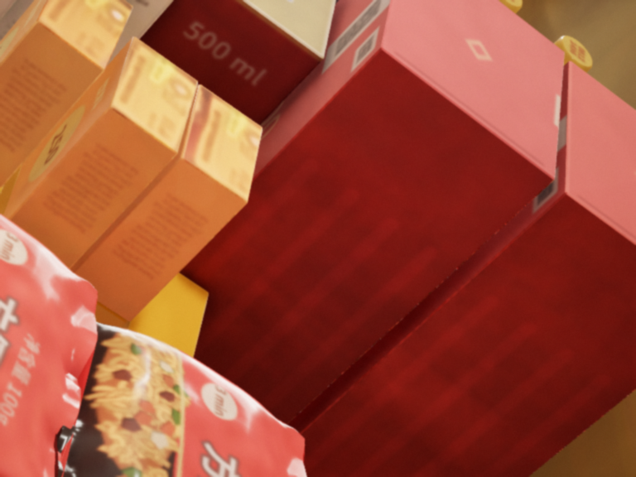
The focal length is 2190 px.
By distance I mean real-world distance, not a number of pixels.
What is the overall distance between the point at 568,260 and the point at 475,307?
62mm

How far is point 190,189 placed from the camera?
1.128m

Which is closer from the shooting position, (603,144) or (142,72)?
(142,72)

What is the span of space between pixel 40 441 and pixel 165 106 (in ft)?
0.650

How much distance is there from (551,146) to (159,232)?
0.222 m

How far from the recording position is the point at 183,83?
3.812 ft

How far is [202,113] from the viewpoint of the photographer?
1.156m

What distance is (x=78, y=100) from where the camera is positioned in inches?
44.70

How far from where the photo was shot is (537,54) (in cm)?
126.0

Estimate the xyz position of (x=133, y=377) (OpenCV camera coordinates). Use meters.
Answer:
(-0.093, 0.070, 1.101)

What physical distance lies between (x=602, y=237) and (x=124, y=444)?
0.297 m

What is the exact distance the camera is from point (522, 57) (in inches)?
49.01

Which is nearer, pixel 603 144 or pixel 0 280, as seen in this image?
pixel 0 280

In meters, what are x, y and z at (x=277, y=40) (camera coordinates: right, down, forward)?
(-0.022, -0.109, 1.212)

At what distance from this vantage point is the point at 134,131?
1.112 m

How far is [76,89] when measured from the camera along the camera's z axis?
1130 millimetres

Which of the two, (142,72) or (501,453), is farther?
(501,453)

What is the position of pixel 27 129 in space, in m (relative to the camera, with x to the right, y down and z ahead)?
(-0.152, -0.057, 1.149)

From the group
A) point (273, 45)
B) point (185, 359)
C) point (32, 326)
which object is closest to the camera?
point (32, 326)

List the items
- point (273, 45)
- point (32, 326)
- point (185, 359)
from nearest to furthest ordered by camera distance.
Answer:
point (32, 326) → point (185, 359) → point (273, 45)

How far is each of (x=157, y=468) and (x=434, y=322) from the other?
23.6 centimetres

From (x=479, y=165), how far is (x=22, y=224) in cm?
24.5

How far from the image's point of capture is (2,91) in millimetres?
1138
